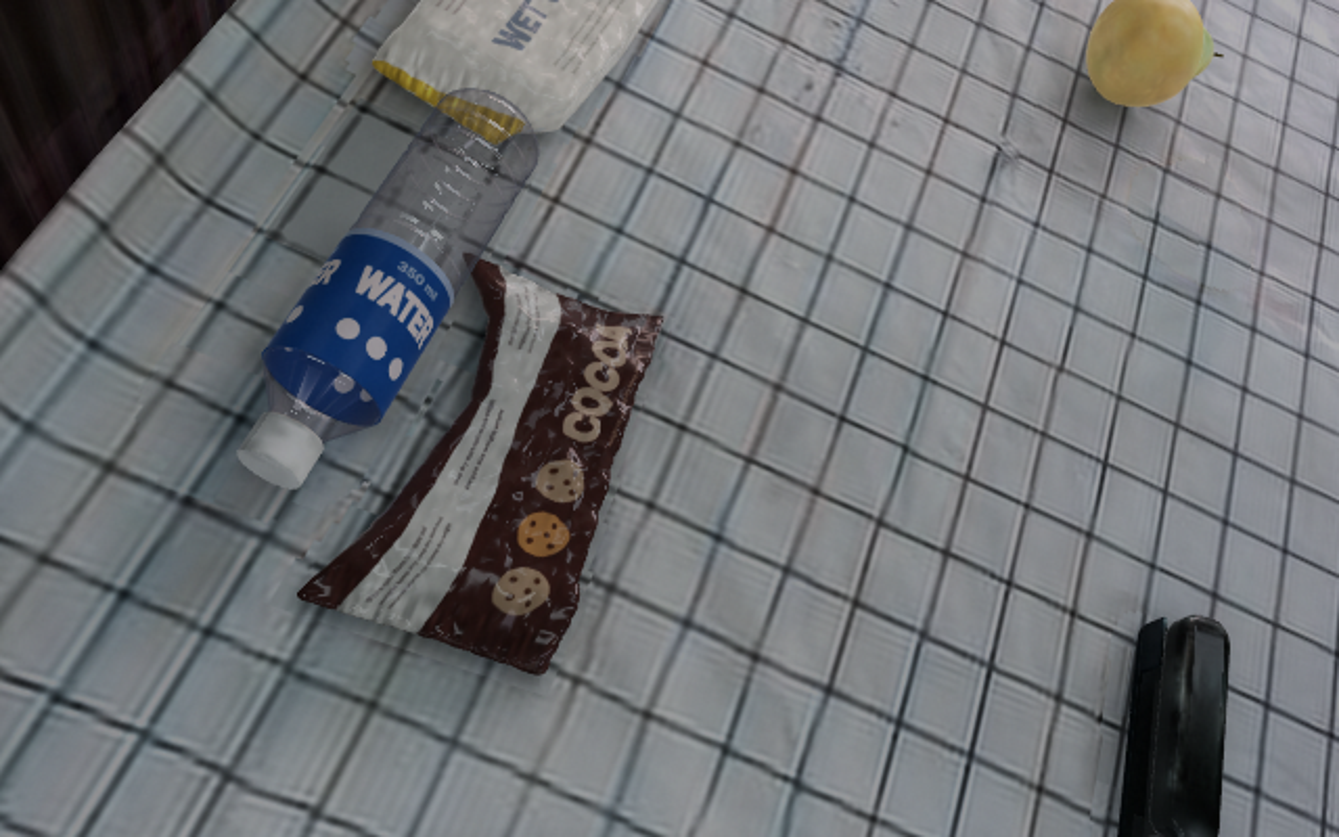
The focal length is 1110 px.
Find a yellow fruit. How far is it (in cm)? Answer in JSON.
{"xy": [1174, 53], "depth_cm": 69.5}
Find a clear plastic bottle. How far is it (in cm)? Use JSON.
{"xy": [484, 139], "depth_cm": 55.2}
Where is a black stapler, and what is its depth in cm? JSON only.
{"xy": [1183, 658], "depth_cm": 54.0}
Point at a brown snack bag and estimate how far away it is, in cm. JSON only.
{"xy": [559, 360], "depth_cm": 55.3}
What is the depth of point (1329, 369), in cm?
69.7
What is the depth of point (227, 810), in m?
0.452
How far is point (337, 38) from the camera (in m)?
0.625
